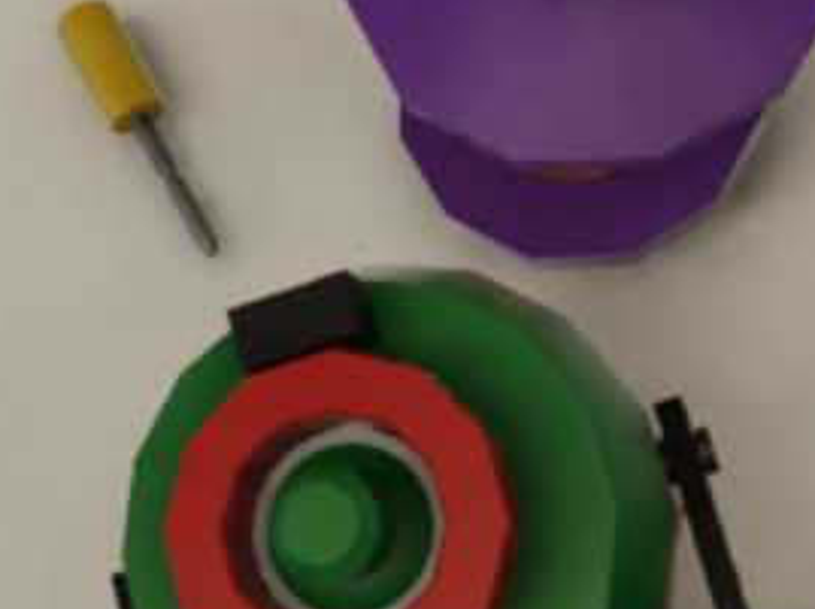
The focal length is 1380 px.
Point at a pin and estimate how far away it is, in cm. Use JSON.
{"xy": [101, 46], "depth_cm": 40.4}
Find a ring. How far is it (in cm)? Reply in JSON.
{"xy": [219, 592], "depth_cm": 24.7}
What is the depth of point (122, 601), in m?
0.296
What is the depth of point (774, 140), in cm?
38.3
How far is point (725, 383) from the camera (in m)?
0.378
